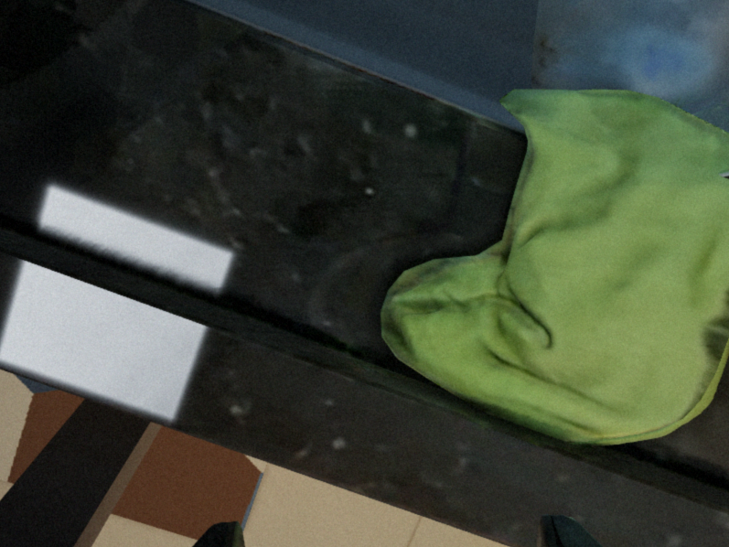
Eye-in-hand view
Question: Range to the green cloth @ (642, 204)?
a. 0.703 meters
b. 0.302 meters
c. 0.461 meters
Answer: b

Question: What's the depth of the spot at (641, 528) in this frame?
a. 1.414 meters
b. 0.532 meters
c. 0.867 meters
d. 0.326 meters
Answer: d

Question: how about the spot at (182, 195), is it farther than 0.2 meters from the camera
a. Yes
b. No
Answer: a

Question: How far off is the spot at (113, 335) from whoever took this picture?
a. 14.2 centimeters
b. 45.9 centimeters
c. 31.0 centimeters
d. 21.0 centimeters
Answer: c

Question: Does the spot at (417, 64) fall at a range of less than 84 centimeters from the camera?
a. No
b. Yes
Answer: b

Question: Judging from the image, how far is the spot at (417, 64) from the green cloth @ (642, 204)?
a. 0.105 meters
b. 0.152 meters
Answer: b

